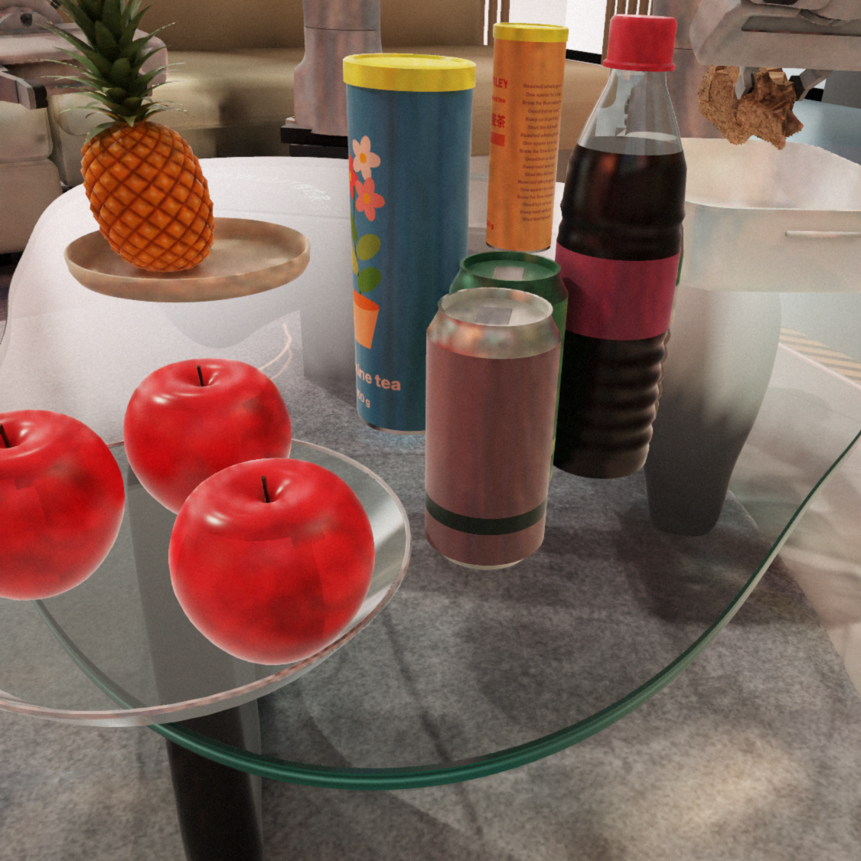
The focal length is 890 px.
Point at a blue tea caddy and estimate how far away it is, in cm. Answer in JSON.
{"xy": [399, 211], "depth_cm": 46.2}
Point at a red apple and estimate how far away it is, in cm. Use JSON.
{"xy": [282, 539], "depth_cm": 30.6}
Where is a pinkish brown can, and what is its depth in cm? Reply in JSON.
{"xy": [507, 374], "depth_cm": 35.8}
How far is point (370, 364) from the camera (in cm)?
51.2
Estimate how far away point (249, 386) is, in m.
0.405
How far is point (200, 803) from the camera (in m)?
0.589
